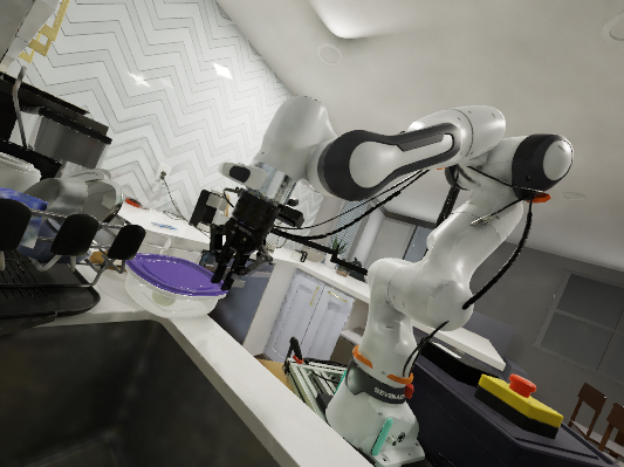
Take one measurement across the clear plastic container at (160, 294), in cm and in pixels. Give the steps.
Real span: about 15.4 cm
Endpoints: (125, 284), (211, 310)
Span in pixels = sqrt((211 - 125)^2 + (310 - 284)^2) = 90 px
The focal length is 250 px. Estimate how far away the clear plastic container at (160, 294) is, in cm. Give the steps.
Depth = focal length * real span / span in pixels = 250 * 15.4 / 90 = 42.8 cm
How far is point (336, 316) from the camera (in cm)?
172.6
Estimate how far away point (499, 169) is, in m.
0.49
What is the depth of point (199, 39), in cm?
151.5
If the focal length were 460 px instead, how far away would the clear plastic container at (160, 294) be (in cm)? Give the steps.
Depth = focal length * real span / span in pixels = 460 * 15.4 / 90 = 78.7 cm
